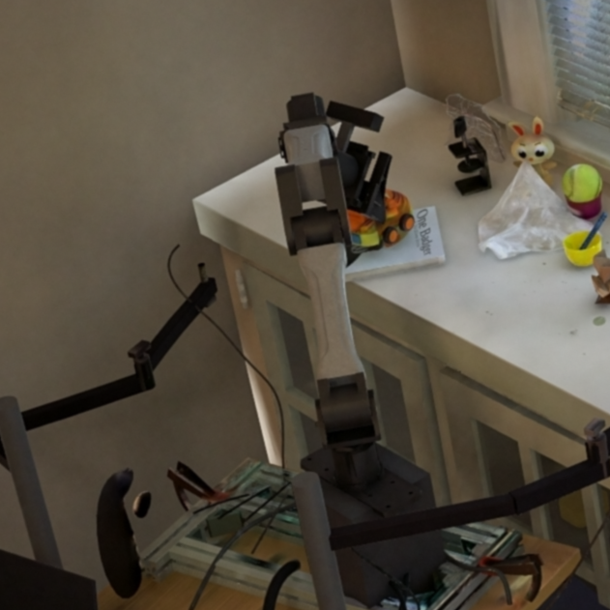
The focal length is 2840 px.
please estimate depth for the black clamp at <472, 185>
4.60 meters
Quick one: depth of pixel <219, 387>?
4.89 meters
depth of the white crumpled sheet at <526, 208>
4.45 meters
